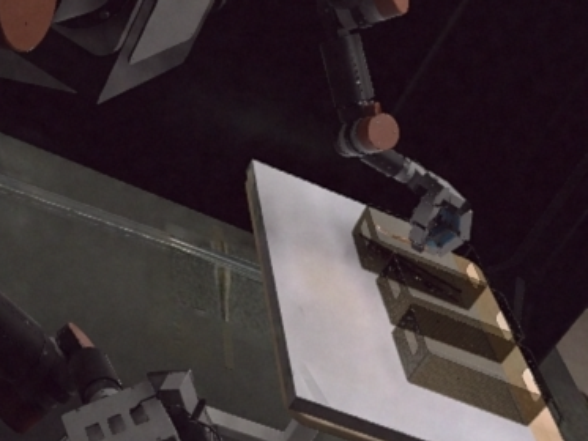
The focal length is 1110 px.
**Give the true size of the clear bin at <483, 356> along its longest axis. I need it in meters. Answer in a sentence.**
Based on the photo, the length of the clear bin at <483, 356> is estimated at 0.30 meters.

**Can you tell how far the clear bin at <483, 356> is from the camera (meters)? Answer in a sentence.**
From where the picture was taken, the clear bin at <483, 356> is about 2.09 meters away.

